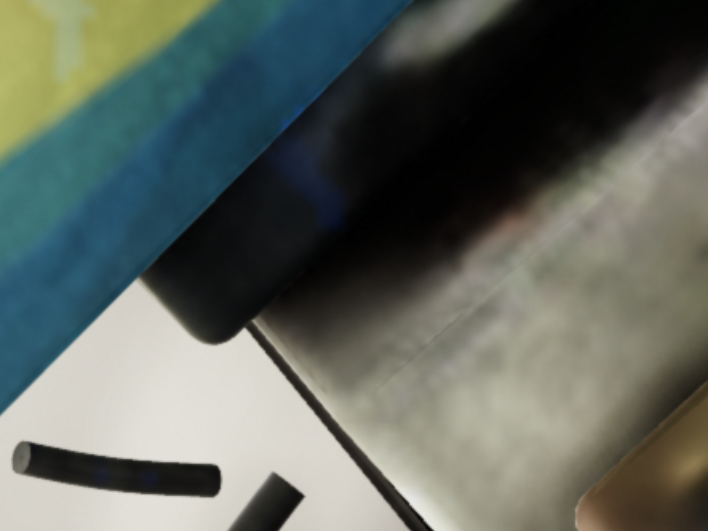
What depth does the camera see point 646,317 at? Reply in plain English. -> That's 602 mm.
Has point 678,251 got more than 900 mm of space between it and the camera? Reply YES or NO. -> NO
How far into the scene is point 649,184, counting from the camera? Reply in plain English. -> It's 593 mm away.
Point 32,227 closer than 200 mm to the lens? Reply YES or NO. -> NO
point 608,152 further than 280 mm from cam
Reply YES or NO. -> YES
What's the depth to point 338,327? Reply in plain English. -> 602 mm.
